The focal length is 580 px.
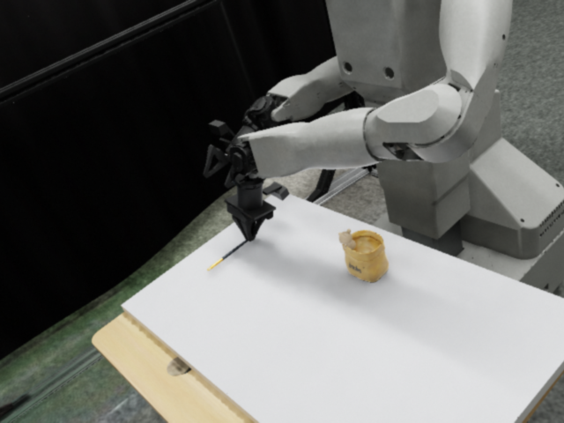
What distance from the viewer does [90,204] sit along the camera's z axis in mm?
2079

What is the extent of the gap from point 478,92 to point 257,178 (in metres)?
0.520

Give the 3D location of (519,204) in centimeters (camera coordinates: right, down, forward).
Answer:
(63.1, -1.8, 157.2)

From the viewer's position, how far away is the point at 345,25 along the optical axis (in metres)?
1.273

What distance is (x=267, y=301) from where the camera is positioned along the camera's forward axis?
1188 millimetres

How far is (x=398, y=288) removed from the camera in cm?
112.8

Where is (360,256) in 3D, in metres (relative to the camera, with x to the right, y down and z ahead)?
(0.152, 0.087, 1.127)

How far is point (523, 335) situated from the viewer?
97.1 cm

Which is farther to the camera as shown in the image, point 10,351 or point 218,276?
point 10,351

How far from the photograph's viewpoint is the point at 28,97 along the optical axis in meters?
1.857

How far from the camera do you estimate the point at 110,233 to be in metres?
2.158

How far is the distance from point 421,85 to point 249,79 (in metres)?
1.525

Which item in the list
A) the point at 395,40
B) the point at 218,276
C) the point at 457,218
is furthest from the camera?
the point at 457,218

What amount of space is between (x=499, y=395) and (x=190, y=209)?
1.754 meters

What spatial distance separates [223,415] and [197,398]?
6.9 centimetres

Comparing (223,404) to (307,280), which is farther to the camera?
(307,280)

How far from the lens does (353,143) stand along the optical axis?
1.010 meters
